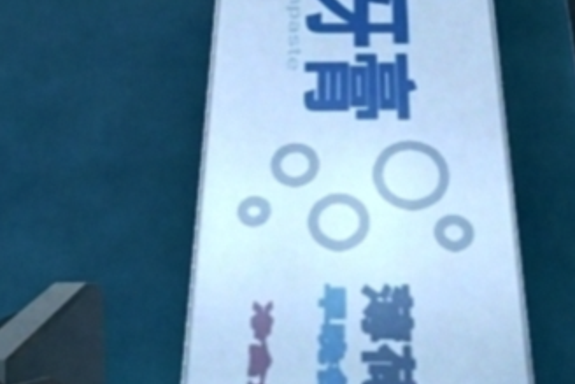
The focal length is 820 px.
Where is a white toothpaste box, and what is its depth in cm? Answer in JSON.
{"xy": [316, 284], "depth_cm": 13.9}
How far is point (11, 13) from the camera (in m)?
0.21
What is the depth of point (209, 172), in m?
0.15
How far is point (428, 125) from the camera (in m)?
0.15
